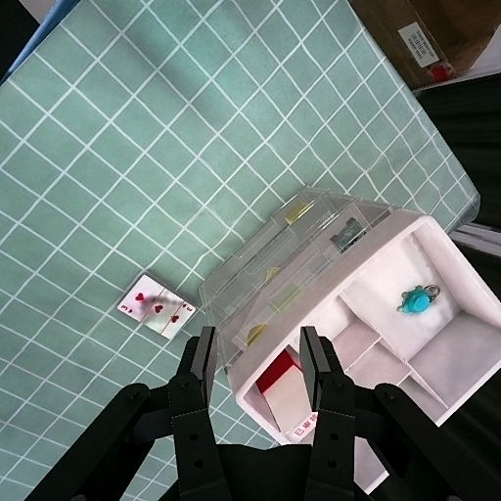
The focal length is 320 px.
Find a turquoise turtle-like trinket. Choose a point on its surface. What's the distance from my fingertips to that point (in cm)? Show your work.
Where the fingertips would meet: pixel (258, 346), depth ≈ 16.9 cm
Turquoise turtle-like trinket: pixel (421, 301), depth ≈ 29.5 cm
Ahead = object depth - fingertip depth = 29.5 - 16.9 = 12.6 cm
Right of the fingertips ≈ 15.2 cm
Down from the fingertips ≈ -0.3 cm
Distance = √(ahead² + right² + down²) = √(12.6² + 15.2² + (-0.3)²) = 19.7 cm
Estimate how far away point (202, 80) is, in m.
0.37
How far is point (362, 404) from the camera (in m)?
0.12
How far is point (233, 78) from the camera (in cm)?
37.8
